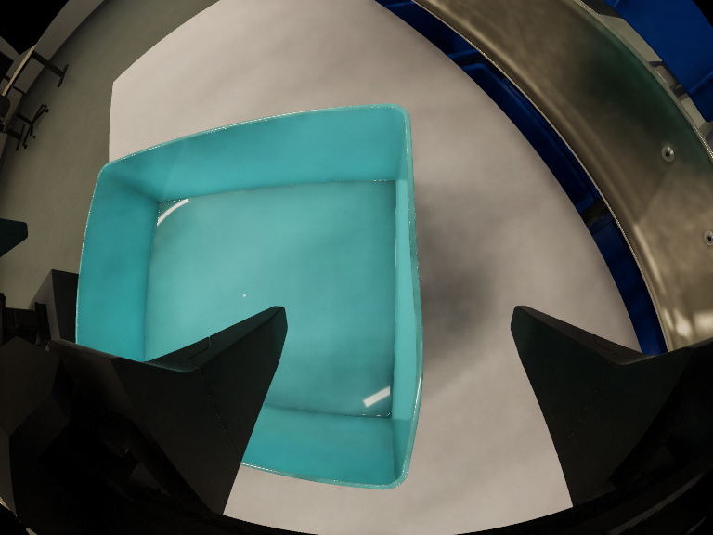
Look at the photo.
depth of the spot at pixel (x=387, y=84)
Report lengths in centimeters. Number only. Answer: 27.6
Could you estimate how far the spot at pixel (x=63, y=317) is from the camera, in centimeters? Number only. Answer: 27.3
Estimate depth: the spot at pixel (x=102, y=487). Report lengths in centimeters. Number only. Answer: 3.1
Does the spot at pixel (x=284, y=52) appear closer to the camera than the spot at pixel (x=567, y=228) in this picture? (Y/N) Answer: N.
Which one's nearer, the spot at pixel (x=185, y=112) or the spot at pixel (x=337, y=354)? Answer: spot at pixel (x=337, y=354)
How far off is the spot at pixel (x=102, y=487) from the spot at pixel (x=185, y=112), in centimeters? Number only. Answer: 43.1
